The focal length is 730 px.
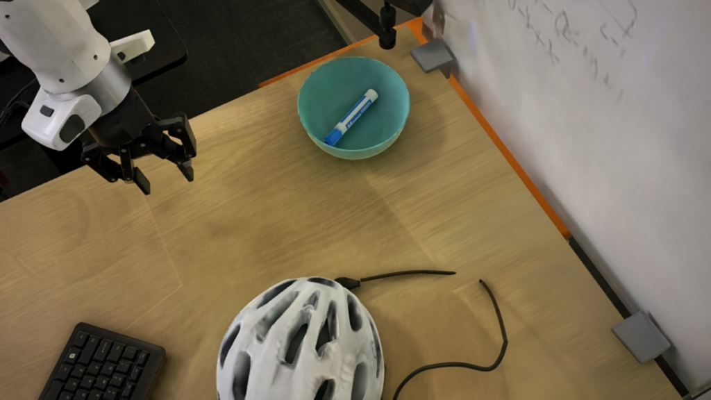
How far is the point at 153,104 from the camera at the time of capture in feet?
6.851

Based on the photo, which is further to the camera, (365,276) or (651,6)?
(365,276)

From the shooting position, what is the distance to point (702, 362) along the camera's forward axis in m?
0.933

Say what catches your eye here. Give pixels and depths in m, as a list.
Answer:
- black cable [474, 367]: 0.838 m

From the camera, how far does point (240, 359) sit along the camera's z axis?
2.858 ft

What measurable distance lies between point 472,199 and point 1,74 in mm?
836

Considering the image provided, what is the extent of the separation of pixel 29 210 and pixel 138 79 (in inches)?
11.93

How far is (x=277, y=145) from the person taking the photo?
114.1 cm

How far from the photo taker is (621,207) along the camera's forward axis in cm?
94.4

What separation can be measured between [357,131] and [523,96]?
0.260m

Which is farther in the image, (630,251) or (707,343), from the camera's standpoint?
(630,251)

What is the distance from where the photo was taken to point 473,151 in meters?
1.128

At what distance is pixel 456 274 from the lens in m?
1.035

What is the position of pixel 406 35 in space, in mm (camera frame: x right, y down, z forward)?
(87, -280, 1236)

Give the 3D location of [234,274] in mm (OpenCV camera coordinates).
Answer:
(-174, 107, 1043)

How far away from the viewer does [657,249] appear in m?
0.911

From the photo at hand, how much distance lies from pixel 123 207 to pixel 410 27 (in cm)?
73.5

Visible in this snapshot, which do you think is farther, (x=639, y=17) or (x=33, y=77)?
(x=33, y=77)
